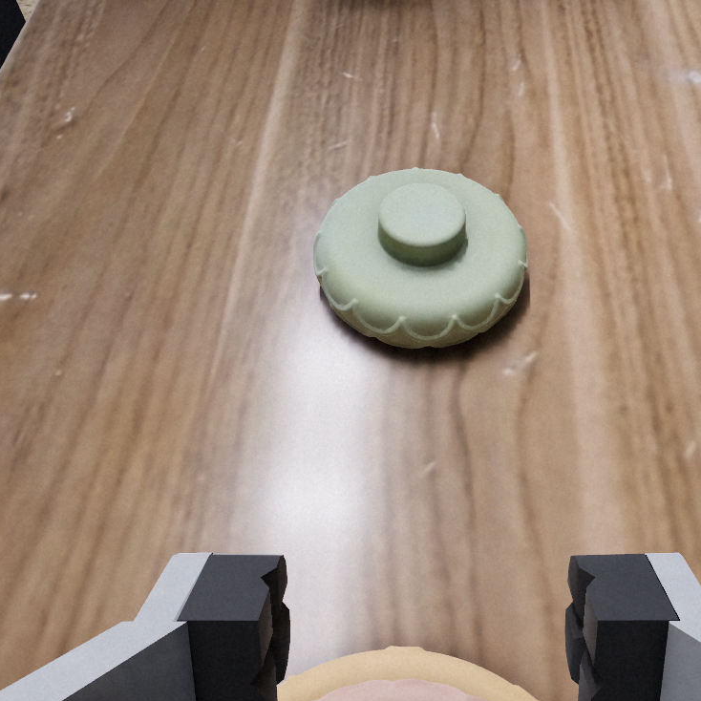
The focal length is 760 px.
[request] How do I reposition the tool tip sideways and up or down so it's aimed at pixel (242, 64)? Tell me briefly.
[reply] The move is 2.9 inches left and 3.4 inches up.
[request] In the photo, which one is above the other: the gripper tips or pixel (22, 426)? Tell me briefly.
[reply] Pixel (22, 426) appears above the gripper tips in the photo.
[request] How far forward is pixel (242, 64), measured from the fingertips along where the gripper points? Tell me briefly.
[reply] Pixel (242, 64) is 9.0 inches ahead.
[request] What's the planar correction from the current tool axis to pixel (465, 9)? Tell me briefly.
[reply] Move 0.7 inches right and 4.4 inches up.
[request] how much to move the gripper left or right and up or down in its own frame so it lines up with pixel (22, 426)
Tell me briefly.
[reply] Shift 4.4 inches left and 0.6 inches down.
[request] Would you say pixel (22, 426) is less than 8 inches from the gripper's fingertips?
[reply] Yes
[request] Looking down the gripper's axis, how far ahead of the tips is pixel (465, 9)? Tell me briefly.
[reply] Roughly 10.3 inches ahead of the tips.
